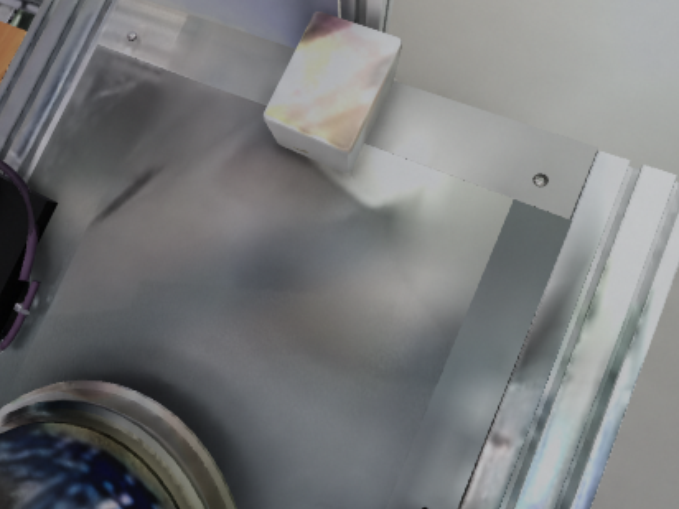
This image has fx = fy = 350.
[request] Measure the width of the white box from the image. Use cm.
[reply] I'd say 7.8 cm.
[request] Where along the depth axis is the white box, counting from the camera? Use cm.
[reply] It's about 23.0 cm away.
